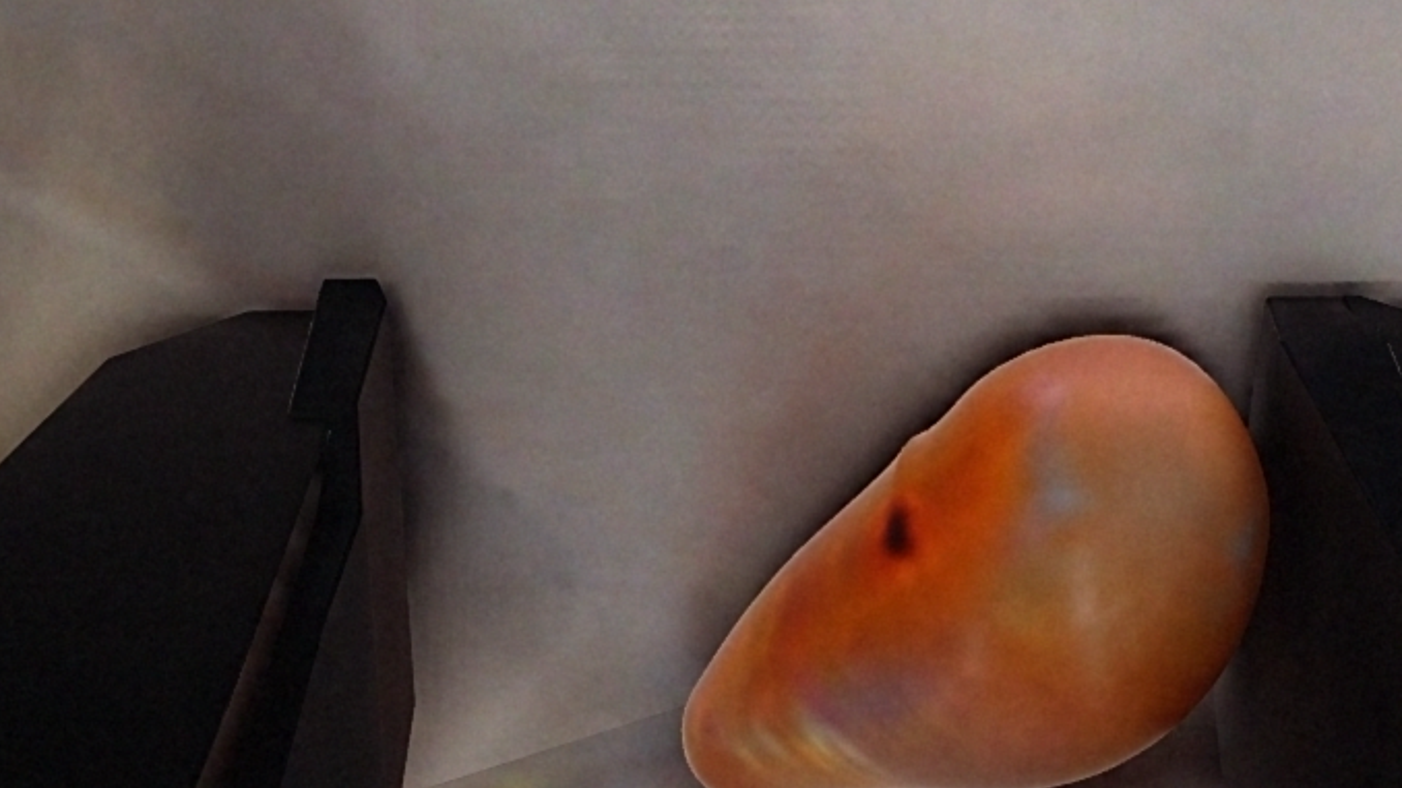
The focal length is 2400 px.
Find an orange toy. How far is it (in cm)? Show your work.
Location: (877, 654)
Opposite edges: (864, 489), (1131, 756)
Size in pixels = sqrt((1131 - 864)^2 + (756 - 489)^2) = 378 px
Real size: about 1.7 cm
Depth = focal length * real size / size in pixels = 2400 * 1.7 / 378 = 10.8 cm
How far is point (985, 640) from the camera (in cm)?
10.5
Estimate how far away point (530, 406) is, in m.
0.118
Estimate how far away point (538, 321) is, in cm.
11.5
